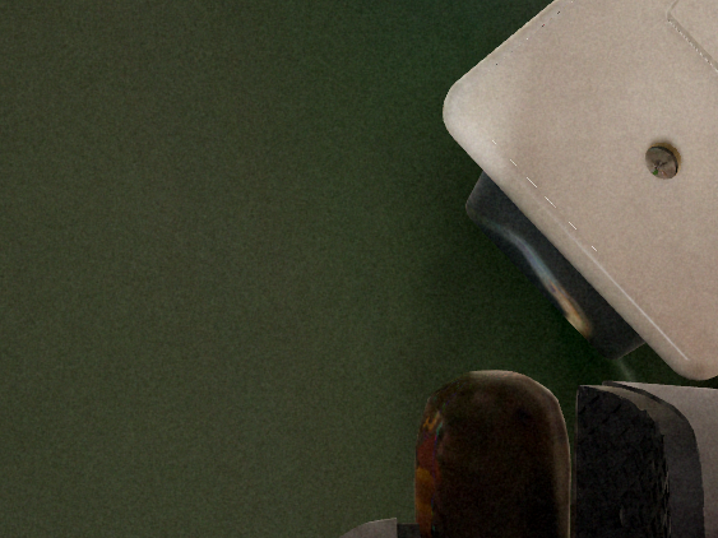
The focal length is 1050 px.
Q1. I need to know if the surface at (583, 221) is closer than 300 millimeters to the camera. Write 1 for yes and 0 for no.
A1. 1

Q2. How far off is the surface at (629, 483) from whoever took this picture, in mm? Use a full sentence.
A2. The z-distance from the camera to the surface at (629, 483) is 91 millimeters.

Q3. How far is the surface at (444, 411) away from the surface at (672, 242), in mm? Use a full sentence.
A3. The vector from the surface at (444, 411) to the surface at (672, 242) has a length of 93 millimeters.

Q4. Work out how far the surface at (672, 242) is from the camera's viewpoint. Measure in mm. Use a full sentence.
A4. The estimated depth of the surface at (672, 242) from the camera is 191 millimeters.

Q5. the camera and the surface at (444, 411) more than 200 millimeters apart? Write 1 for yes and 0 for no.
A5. 0

